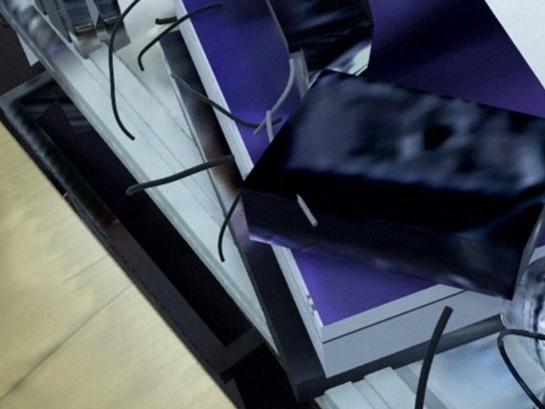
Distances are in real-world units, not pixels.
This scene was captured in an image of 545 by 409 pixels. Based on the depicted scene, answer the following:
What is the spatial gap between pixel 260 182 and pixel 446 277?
0.10 m

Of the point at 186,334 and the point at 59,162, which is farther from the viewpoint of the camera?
the point at 59,162

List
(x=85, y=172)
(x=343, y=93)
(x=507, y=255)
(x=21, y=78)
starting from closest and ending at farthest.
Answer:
(x=507, y=255) → (x=343, y=93) → (x=85, y=172) → (x=21, y=78)

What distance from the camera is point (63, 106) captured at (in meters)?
1.05

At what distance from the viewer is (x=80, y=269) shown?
21.73 inches

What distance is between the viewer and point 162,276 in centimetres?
87.3

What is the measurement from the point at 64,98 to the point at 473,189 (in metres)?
0.66

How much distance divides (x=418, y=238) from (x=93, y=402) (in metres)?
0.18

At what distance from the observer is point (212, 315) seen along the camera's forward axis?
3.683 ft

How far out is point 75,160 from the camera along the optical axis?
110.8cm

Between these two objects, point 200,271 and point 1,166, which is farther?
point 200,271

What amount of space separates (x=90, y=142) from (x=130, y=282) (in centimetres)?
58.5

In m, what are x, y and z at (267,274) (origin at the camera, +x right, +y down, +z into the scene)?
(-0.003, 0.040, 0.574)

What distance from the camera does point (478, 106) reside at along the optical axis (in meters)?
0.50

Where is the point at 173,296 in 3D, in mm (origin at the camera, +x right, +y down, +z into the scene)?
(-85, 79, 860)

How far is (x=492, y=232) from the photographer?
0.46 metres

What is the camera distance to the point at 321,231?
1.617 ft
